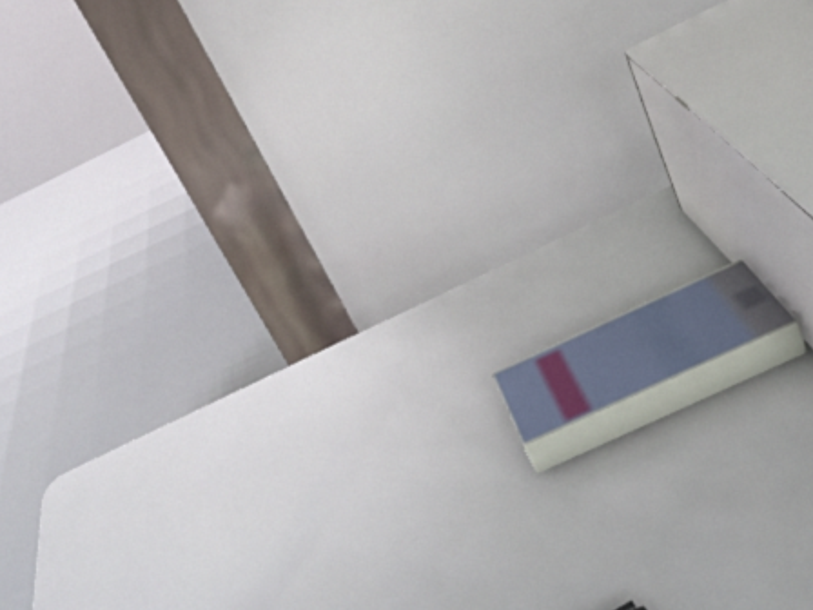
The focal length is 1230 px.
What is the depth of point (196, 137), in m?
0.894
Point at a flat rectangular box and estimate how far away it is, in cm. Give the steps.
Position in the image: (594, 400)
Edge pixels: (513, 422), (779, 302)
Size in the image = √((779 − 513)² + (422 − 302)²) = 292 px
Actual size ≈ 15.6 cm
Distance = focal length × actual size ÷ size in the image = 1230 × 15.6 ÷ 292 = 65.7 cm
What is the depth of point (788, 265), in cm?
62.2
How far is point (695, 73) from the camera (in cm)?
68.9
